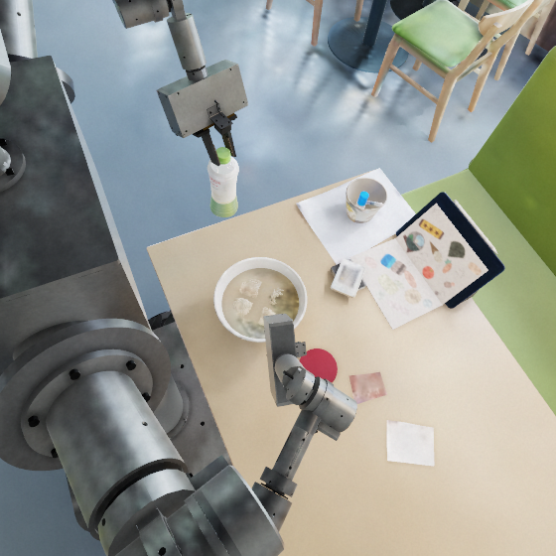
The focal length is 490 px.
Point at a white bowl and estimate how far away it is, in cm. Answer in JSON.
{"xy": [229, 280], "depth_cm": 113.4}
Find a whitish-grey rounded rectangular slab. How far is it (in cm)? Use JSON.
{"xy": [348, 276], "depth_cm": 123.9}
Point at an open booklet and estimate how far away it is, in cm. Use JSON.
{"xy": [416, 280], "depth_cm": 128.4}
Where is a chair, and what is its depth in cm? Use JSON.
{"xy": [446, 33], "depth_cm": 232.7}
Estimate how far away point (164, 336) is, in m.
1.567
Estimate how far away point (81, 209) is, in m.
0.471
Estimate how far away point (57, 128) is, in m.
0.516
